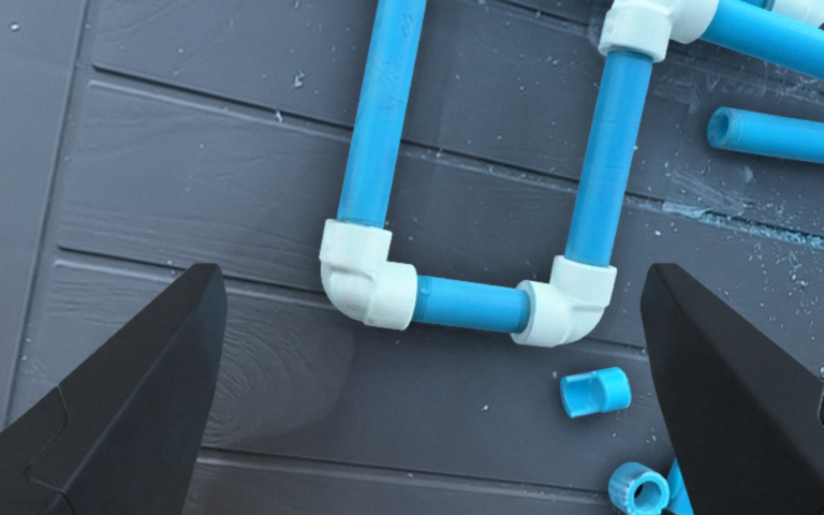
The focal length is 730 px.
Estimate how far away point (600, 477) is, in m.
0.39
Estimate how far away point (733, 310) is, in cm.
10.8
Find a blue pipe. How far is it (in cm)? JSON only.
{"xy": [800, 143], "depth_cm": 38.0}
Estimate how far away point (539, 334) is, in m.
0.34
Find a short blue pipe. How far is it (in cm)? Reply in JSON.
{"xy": [650, 497], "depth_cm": 38.3}
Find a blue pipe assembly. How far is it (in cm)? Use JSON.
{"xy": [380, 302], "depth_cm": 31.6}
